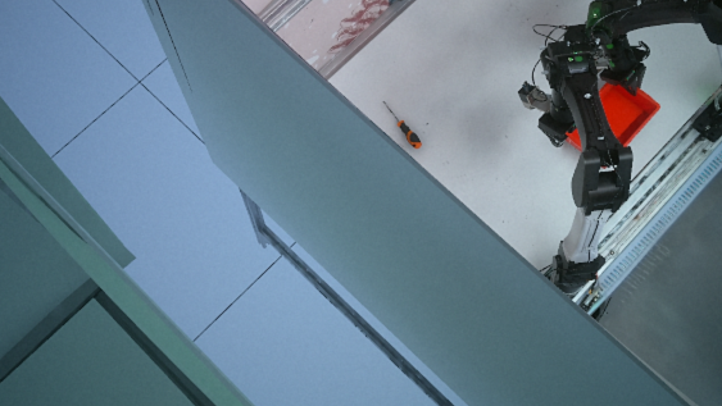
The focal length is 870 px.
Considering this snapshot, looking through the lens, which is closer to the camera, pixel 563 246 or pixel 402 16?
pixel 563 246

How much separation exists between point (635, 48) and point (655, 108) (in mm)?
176

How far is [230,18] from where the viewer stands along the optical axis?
1187mm

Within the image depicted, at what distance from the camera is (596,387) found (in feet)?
3.849

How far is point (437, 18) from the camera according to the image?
2.208 meters

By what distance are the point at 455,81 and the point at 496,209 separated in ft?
1.124

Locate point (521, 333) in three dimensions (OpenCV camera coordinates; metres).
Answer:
(0.228, 0.186, 1.253)

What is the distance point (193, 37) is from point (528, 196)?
961mm

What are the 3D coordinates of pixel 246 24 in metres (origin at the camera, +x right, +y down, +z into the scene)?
(-0.152, -0.237, 1.153)

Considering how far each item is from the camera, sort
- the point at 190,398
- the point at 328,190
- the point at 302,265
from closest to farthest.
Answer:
the point at 328,190 → the point at 190,398 → the point at 302,265

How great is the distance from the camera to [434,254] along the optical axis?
4.226 ft

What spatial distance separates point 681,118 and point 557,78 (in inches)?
21.85

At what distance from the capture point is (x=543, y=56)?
1.828m

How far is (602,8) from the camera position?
6.187 ft

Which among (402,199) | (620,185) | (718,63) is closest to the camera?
(402,199)

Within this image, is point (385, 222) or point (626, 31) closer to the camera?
point (385, 222)

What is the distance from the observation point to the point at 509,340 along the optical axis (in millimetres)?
1323

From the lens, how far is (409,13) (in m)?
2.212

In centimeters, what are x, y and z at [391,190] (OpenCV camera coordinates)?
(4.3, -1.8, 121.1)

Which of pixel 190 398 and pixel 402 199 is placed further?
pixel 190 398

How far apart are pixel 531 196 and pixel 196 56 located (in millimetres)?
918

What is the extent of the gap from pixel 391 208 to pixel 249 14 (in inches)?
13.72

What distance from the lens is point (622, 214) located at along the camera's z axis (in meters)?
2.043
